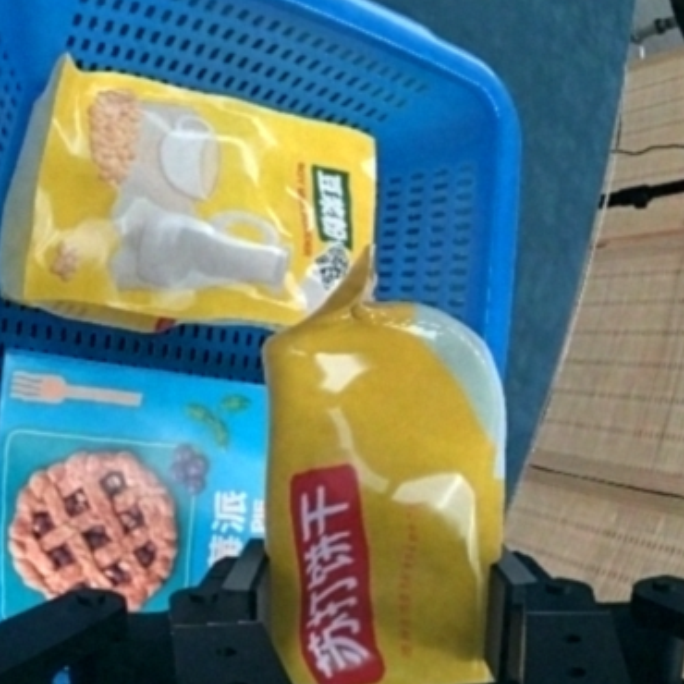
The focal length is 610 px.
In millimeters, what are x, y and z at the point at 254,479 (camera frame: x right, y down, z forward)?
(-39, 62, 269)

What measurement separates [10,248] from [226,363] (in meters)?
0.129

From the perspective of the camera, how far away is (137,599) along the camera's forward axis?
242 mm

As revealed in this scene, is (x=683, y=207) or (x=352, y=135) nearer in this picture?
(x=352, y=135)

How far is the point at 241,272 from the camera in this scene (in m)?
0.249

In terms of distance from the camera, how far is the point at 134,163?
0.718ft

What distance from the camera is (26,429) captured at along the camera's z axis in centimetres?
21.9

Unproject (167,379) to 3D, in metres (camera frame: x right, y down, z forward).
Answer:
(-0.073, 0.017, 0.248)

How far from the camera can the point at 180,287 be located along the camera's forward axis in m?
0.237

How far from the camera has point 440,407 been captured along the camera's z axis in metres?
0.116

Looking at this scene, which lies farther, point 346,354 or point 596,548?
point 596,548

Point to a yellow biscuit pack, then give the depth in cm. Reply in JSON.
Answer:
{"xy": [363, 498], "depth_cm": 11.3}

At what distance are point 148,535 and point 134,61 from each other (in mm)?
217

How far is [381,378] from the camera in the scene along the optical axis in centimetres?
11.9

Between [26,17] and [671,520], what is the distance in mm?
1017

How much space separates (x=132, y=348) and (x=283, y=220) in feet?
0.337

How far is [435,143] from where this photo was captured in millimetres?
309
